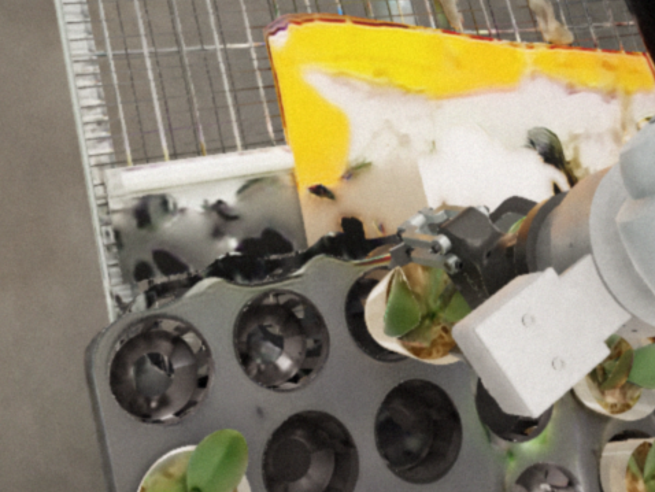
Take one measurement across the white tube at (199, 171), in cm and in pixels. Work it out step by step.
Real span ≈ 16.3 cm
Endpoints: (107, 185), (293, 157)
Span in the image = √((293 − 107)² + (185 − 157)²) = 188 px
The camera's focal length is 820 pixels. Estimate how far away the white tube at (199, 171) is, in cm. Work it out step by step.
Depth = focal length × real span / span in the image = 820 × 16.3 / 188 = 71.1 cm
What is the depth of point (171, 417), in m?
0.591
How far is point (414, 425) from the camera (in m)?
0.676
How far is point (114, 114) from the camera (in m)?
1.308
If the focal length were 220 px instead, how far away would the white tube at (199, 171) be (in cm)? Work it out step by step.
Depth = focal length × real span / span in the image = 220 × 16.3 / 188 = 19.1 cm
